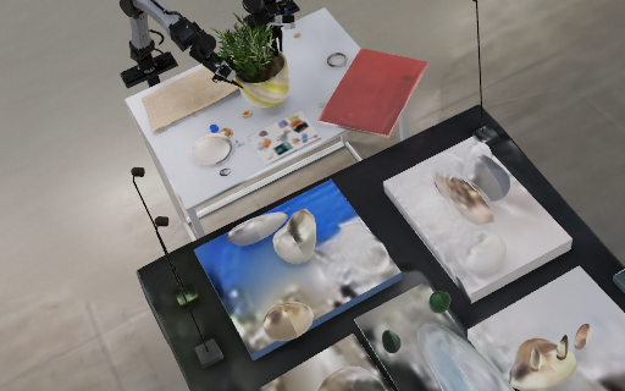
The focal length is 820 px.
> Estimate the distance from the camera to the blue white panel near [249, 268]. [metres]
2.43 m
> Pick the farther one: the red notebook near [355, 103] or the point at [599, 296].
the red notebook near [355, 103]
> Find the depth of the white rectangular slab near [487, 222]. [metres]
2.28 m
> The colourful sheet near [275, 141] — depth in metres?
2.74 m
